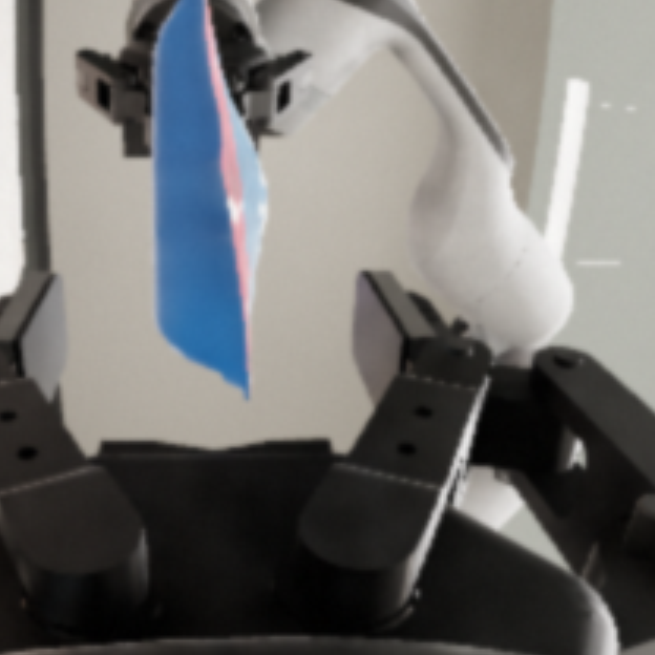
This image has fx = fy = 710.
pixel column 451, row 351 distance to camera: 116 millimetres.
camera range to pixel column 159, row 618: 63 millimetres.
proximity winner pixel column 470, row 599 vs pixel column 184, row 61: Pixel column 470, row 599.
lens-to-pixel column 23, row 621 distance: 60 millimetres.
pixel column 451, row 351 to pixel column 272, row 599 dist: 60 millimetres.
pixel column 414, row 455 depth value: 82 millimetres.
